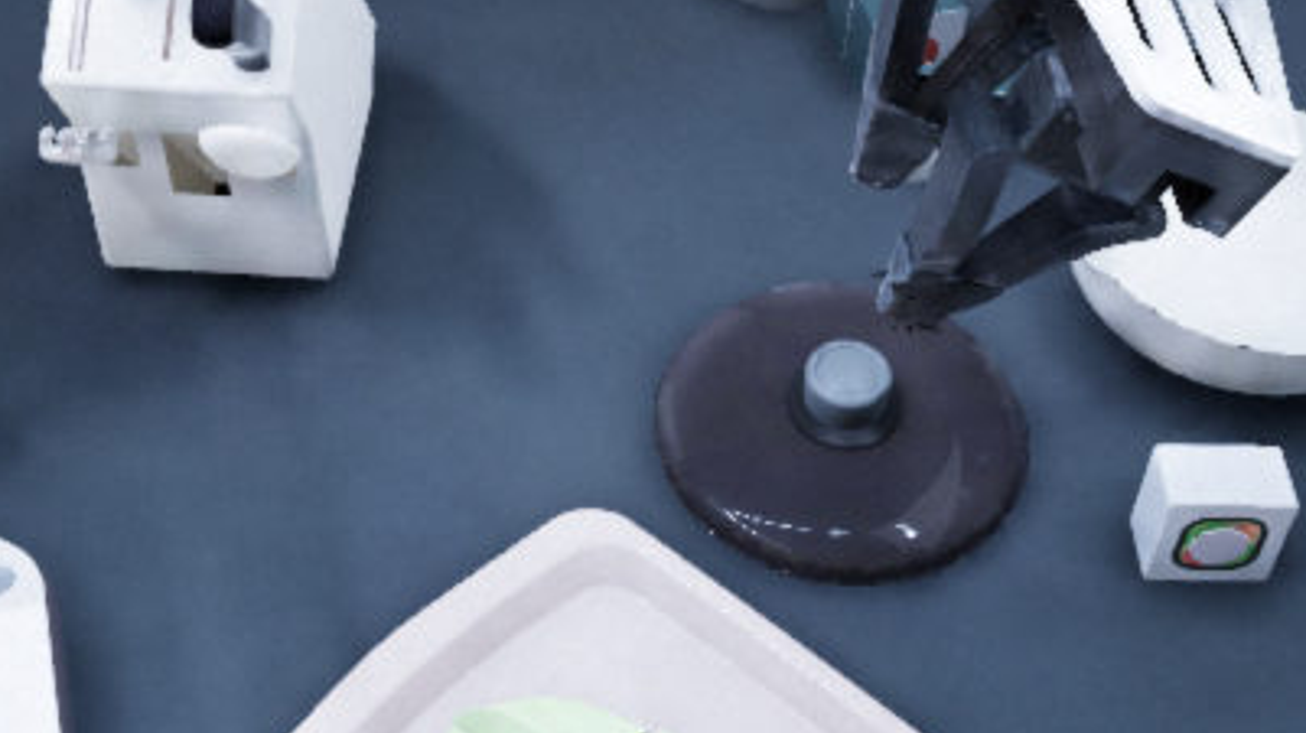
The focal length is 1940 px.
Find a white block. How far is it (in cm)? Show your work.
Position in the image: (1177, 513)
Endpoints: (1134, 513), (1296, 513)
Apparent size = 1296 - 1134 = 162 px
True size ≈ 4.6 cm
Distance = focal length · true size / apparent size = 1940 · 4.6 / 162 = 55.1 cm
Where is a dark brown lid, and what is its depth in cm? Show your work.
Position in the image: (802, 470)
Endpoints: (667, 364), (1016, 506)
Apparent size = √((1016 - 667)² + (506 - 364)²) = 377 px
True size ≈ 11.3 cm
Distance = focal length · true size / apparent size = 1940 · 11.3 / 377 = 58.1 cm
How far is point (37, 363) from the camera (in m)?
0.599
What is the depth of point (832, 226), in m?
0.655
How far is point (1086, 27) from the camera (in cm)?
42.2
